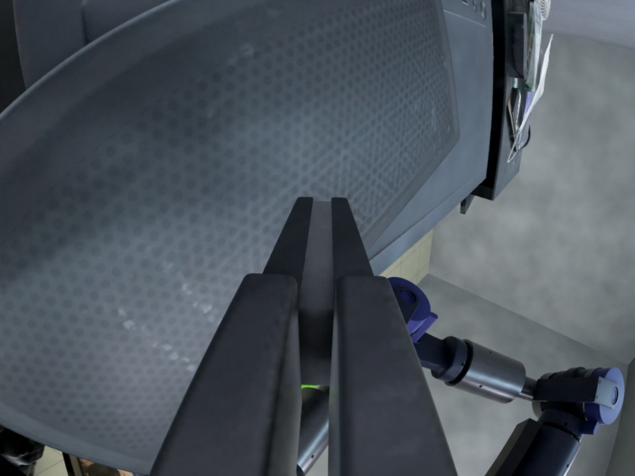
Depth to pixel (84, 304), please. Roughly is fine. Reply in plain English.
Roughly 0.08 meters from the viewpoint.
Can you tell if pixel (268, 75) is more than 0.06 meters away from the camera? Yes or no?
Yes.
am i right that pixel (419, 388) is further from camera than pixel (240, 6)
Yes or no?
No.
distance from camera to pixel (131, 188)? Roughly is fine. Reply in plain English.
0.08 meters from the camera.
